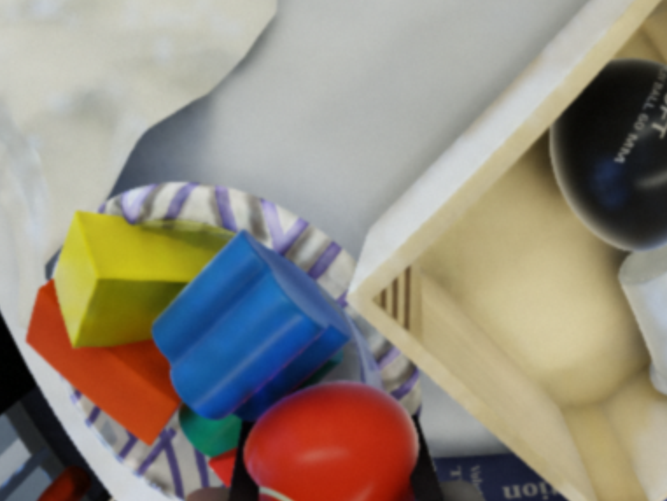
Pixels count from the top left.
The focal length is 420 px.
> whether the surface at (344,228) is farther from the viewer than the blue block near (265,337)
Yep.
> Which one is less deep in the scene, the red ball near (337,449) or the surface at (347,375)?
red ball near (337,449)
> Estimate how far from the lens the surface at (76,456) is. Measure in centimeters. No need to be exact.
141
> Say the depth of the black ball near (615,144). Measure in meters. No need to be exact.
0.08
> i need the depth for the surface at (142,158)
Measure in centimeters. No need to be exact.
16
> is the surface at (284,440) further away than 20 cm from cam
Nope.
